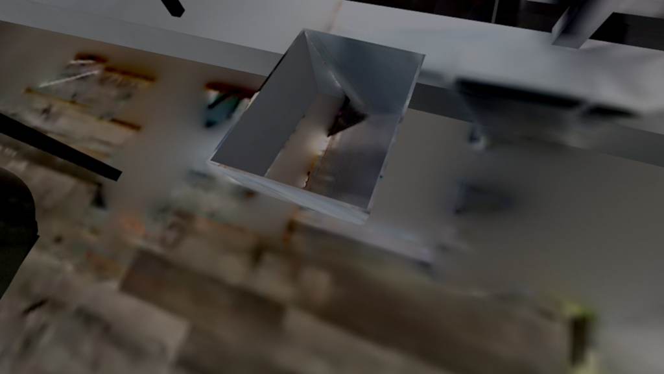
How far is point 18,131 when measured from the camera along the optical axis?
0.525 meters

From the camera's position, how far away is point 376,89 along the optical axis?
67.8 centimetres

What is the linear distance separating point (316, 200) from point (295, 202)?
155 millimetres

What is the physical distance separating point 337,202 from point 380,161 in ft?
0.862

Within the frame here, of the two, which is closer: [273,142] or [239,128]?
[239,128]

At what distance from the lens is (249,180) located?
54.1 cm

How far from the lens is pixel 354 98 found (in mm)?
739

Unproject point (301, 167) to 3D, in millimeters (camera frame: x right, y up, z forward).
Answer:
(-79, 49, 698)

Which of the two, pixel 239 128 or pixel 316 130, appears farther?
pixel 316 130

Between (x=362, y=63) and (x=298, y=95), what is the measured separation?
17.4cm

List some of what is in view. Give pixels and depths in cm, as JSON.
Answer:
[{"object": "storage bin", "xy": [334, 131], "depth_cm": 72.5}]

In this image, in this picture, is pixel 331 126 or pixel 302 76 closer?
pixel 302 76

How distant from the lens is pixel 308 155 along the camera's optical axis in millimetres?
708

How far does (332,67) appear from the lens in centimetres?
67.3

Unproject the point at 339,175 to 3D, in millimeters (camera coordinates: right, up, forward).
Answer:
(19, 28, 681)

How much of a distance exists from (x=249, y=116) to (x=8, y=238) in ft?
1.891

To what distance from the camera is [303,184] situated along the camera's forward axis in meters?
0.682

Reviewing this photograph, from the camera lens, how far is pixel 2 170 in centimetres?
66.0
